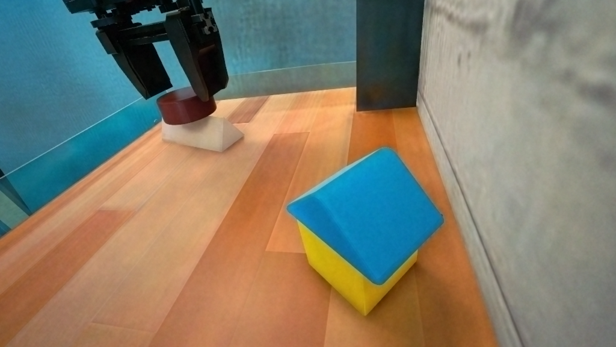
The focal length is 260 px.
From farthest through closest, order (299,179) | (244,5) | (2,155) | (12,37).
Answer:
(2,155)
(12,37)
(244,5)
(299,179)

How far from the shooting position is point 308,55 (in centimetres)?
31.9

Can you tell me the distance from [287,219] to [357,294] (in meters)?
0.055

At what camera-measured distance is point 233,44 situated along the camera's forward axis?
0.335 m

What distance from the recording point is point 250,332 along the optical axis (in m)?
0.088

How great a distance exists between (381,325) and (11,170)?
83.3 centimetres

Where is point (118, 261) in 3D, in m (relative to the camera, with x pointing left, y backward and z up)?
(0.089, -0.123, -0.041)

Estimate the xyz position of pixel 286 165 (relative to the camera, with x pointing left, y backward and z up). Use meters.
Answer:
(0.014, -0.165, 0.005)

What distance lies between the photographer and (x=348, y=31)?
29.7 cm

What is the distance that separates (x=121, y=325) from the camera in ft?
0.319

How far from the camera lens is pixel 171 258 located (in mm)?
119

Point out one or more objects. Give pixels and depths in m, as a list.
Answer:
- blue roof block (375, 228): 0.065 m
- dark red cylinder (175, 100): 0.182 m

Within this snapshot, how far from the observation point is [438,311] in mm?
83

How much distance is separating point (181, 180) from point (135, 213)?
0.106ft

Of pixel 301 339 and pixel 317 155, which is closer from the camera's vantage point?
pixel 301 339

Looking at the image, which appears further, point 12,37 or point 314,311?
point 12,37

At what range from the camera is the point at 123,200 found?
0.538ft

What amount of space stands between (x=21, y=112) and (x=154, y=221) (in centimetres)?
57.8
